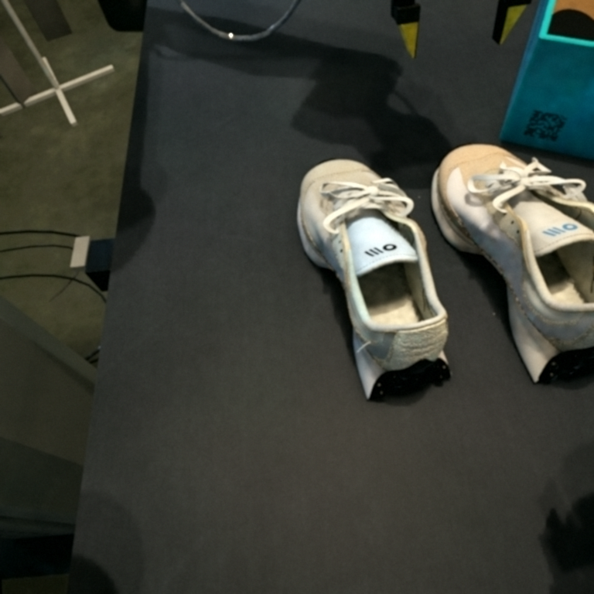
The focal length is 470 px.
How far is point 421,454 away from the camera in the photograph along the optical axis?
1.445 feet

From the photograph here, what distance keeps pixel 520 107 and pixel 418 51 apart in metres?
0.23

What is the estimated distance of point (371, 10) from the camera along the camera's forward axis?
78.0cm

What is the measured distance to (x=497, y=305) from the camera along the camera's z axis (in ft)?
1.66

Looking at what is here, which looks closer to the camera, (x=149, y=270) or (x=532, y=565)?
(x=532, y=565)

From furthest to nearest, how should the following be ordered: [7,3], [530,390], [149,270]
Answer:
[7,3] → [149,270] → [530,390]

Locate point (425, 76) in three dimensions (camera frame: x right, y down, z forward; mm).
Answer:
(189, -325, 692)

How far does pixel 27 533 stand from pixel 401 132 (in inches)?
41.14

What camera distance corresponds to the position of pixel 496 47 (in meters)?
0.71

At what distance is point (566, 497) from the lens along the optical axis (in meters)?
0.41

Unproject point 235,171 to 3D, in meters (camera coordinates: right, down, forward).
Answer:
(-0.082, -0.168, 0.630)

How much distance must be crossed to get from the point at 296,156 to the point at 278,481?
1.350 ft

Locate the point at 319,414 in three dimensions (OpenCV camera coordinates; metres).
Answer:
(0.023, 0.116, 0.466)

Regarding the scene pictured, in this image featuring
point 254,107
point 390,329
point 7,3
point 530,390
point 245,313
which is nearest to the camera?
point 390,329

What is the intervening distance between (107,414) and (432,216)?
429 millimetres

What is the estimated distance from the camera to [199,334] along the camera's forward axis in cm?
51.8

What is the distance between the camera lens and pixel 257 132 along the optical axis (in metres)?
0.66

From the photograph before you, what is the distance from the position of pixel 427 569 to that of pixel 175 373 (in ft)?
0.98

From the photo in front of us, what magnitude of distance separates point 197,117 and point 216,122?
1.25 inches

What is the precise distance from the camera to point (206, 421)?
18.53 inches

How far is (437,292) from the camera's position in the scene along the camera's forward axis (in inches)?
20.48

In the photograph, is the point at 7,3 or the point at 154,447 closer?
the point at 154,447

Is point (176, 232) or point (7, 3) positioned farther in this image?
point (7, 3)
